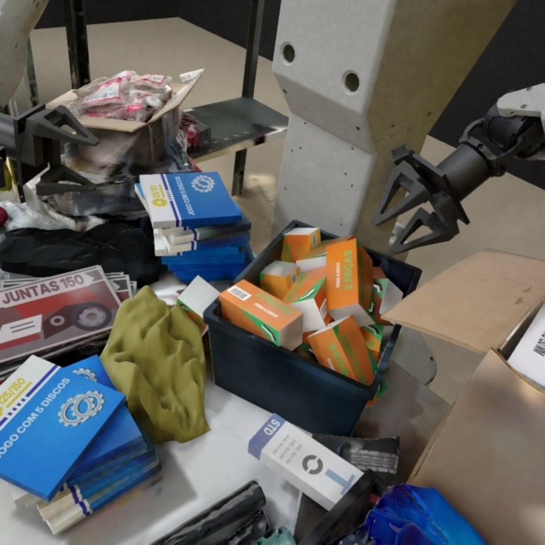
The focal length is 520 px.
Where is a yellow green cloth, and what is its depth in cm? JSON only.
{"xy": [147, 360], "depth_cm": 64.4}
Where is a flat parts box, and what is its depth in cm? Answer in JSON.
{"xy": [169, 191], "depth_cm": 77.4}
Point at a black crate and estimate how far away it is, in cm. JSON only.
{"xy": [263, 382], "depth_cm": 65.8}
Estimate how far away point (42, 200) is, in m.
0.89
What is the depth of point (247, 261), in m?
0.83
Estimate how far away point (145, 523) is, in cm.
55.7
